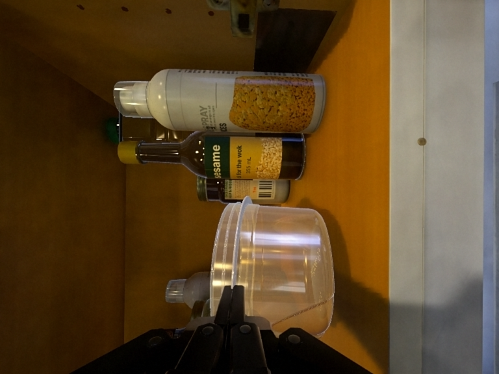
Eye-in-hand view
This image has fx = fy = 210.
Prompt: Calculate the tool-frame translation, excluding approach, that aligns the gripper with the white spray can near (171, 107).
Response: Left: 2.4 inches, up: 5.6 inches.

Prompt: What is the depth gap between the gripper fingertips and the white spray can, along the approach direction only?
Response: Approximately 2.2 inches.

